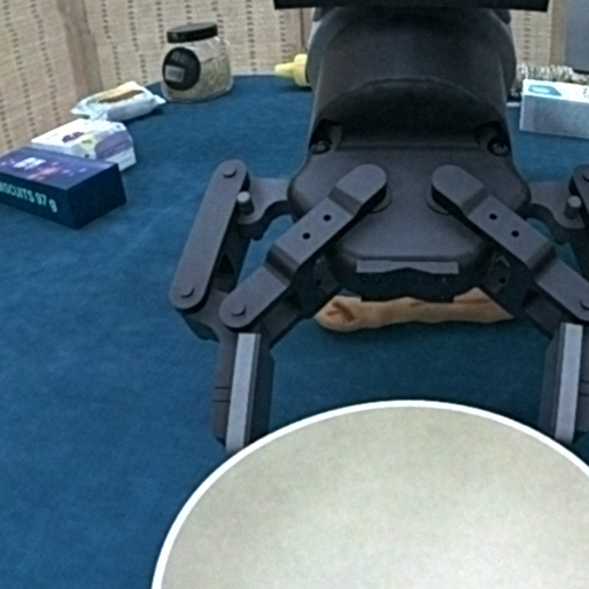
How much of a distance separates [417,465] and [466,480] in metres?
0.016

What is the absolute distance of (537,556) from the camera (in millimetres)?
153

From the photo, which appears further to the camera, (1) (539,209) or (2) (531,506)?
(1) (539,209)

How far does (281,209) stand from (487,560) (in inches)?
5.38

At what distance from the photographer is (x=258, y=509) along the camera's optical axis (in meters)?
0.165

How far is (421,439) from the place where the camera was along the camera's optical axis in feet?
0.559

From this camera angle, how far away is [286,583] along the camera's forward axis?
6.61 inches

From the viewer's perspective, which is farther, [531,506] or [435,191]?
[435,191]

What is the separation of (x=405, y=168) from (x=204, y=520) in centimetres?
12.9

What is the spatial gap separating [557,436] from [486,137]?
0.356 feet

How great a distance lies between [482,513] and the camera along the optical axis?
168 millimetres

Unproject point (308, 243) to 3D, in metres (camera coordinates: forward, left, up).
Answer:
(0.185, -0.004, 0.015)

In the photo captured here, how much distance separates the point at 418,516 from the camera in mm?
177

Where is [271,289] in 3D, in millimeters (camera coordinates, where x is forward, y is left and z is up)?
(186, 7, 1)

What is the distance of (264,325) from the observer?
192 millimetres

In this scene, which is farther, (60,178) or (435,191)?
(60,178)

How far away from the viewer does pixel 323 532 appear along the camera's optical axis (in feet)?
0.578
